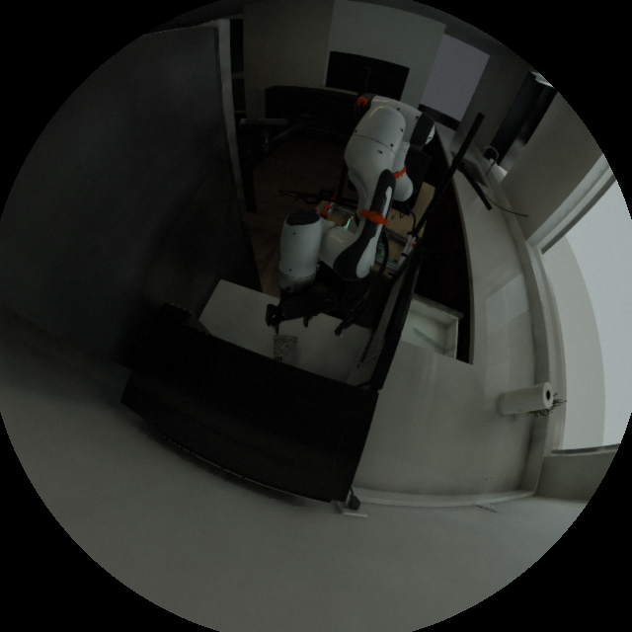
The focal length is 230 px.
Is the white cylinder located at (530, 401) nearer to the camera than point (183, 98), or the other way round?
point (183, 98)
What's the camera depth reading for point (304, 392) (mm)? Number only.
479
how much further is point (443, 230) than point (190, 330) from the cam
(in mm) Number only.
1156
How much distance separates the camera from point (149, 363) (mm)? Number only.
458
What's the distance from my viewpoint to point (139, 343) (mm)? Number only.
520
